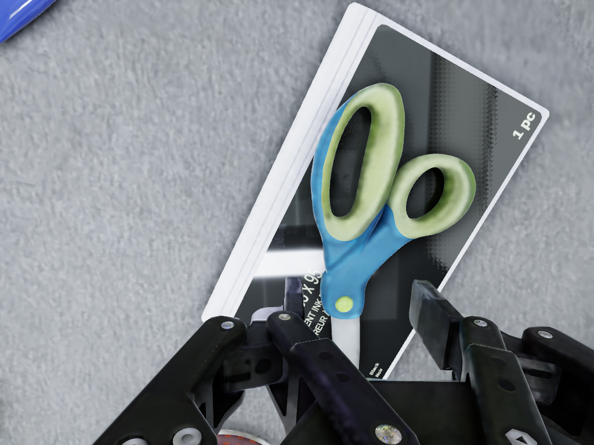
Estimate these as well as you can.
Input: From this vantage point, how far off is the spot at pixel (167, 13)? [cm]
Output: 18.8cm
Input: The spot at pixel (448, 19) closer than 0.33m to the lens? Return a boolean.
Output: True
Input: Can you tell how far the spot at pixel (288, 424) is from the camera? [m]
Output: 0.102m
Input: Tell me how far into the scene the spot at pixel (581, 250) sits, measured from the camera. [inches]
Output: 8.8in
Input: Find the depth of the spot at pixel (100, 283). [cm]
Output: 21.9cm
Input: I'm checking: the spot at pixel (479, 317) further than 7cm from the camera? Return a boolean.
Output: True
